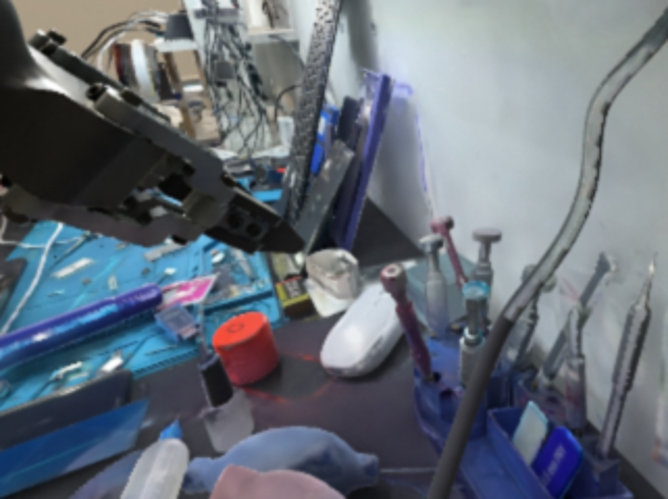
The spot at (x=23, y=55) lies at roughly 5 inches from the camera.
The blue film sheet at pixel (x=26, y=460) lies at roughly 15 inches from the camera.
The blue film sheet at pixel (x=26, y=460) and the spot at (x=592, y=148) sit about 16 inches from each other.
